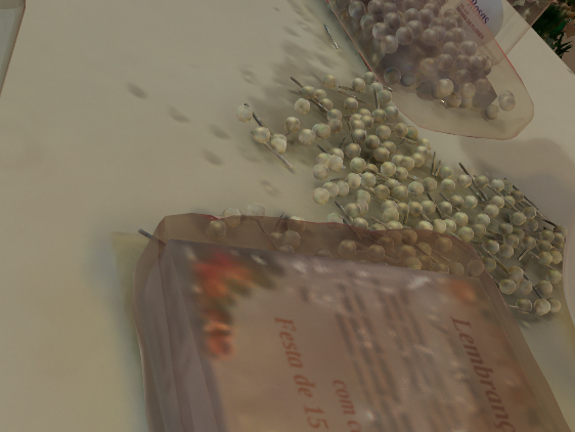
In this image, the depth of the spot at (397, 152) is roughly 9.8 inches.
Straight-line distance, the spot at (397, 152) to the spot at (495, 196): 1.7 inches.
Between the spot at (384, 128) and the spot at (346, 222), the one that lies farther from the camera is the spot at (384, 128).
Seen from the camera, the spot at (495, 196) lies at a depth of 10.3 inches.
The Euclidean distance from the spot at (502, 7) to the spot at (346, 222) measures 6.6 inches.
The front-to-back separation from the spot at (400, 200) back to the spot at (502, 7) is 3.6 inches.
